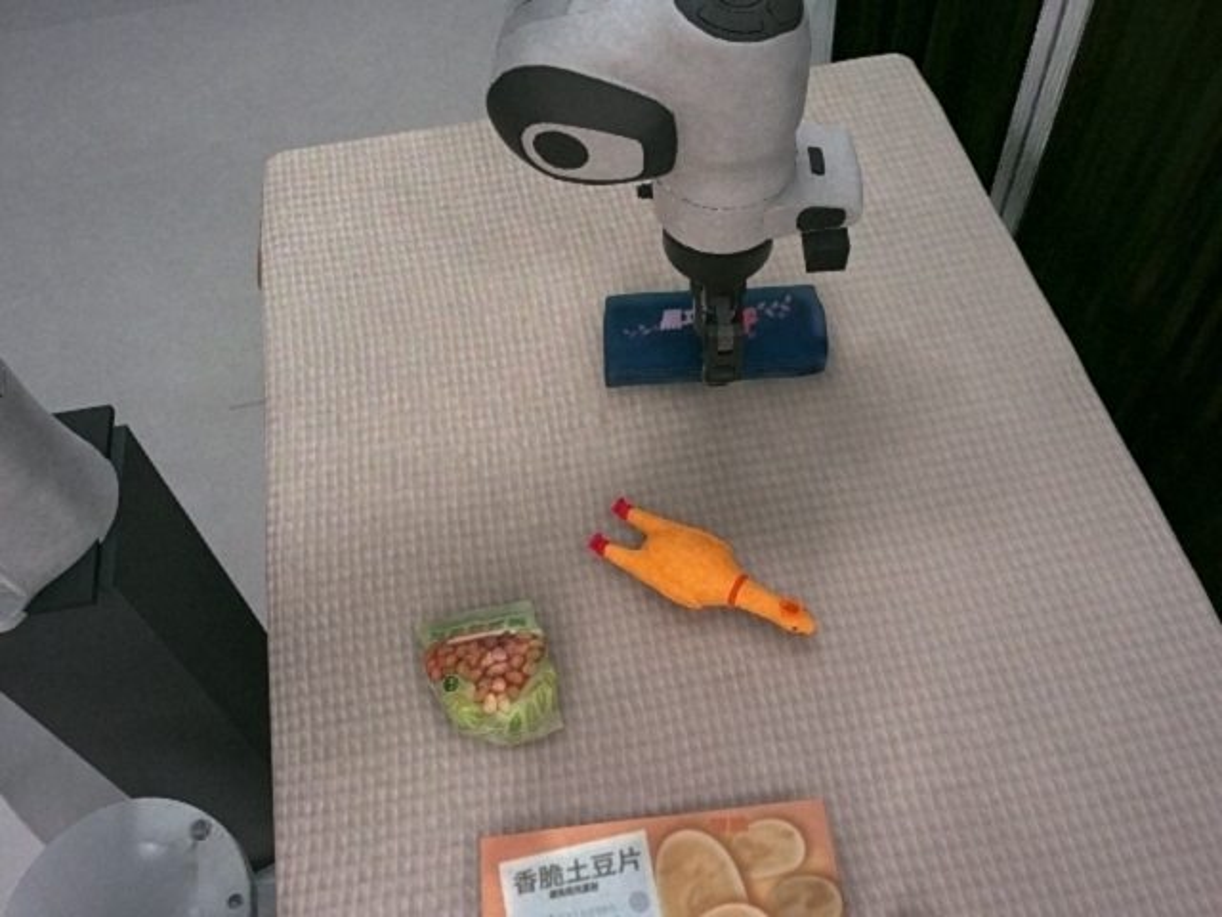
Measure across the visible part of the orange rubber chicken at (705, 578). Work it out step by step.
Physical size ≈ 4.9 cm
Endpoints: (689, 607), (726, 544)
Apparent size = √((726 - 689)² + (607 - 544)²) = 73 px
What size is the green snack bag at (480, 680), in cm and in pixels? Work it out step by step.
Physical size ≈ 7.6 cm
Endpoints: (435, 692), (551, 663)
Apparent size = √((551 - 435)² + (692 - 663)²) = 120 px
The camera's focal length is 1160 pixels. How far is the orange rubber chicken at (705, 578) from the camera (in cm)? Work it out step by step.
Distance from the camera = focal length × physical size / apparent size = 1160 × 4.9 / 73 = 77.9 cm
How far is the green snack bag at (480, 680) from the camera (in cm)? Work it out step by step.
Distance from the camera = focal length × physical size / apparent size = 1160 × 7.6 / 120 = 73.5 cm
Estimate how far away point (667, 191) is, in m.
0.702
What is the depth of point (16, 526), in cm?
77.0
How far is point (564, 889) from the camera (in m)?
0.646
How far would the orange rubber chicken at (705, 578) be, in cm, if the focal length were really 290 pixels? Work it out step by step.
Distance from the camera = focal length × physical size / apparent size = 290 × 4.9 / 73 = 19.5 cm
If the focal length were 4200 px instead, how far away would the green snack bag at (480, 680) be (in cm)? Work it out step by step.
Distance from the camera = focal length × physical size / apparent size = 4200 × 7.6 / 120 = 266.0 cm
